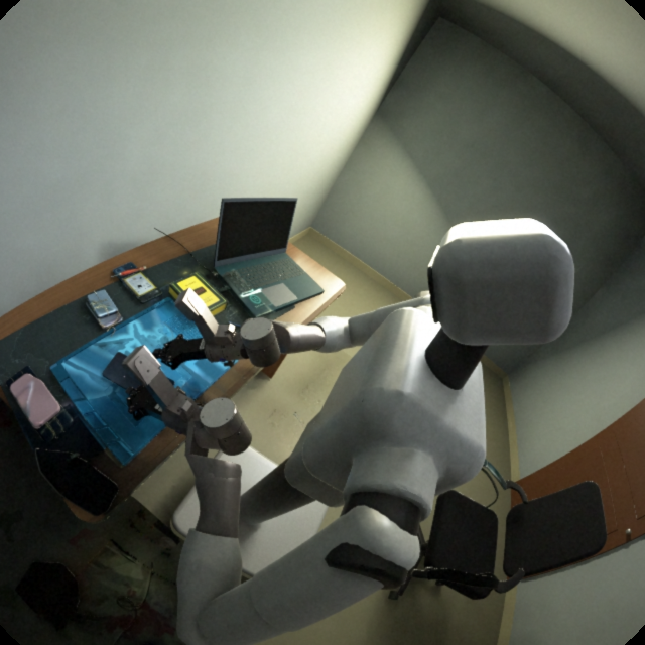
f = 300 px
(1) With the black pouch at (87, 487) as zero, what's the depth of the black office chair at (543, 534), in metres? Digits only.
Solution: 0.499
(2) Can you tell how far the dark desk mat at (21, 347) is from the camera, in metres? Digits only.
Solution: 0.467
(3) What is the depth value of the pink phone at (38, 404), in metres? Digits only.
Solution: 0.410
(4) Please tell me the depth of the open phone at (132, 285) as seen from the camera. In metres, please. Digits only.
Solution: 0.749
(5) Quick one: depth of the pale blue phone at (107, 309), in metres? Digits only.
Solution: 0.647
(6) Which is nearer to the camera, would you say: pixel (364, 546) or pixel (244, 195)?
Solution: pixel (364, 546)
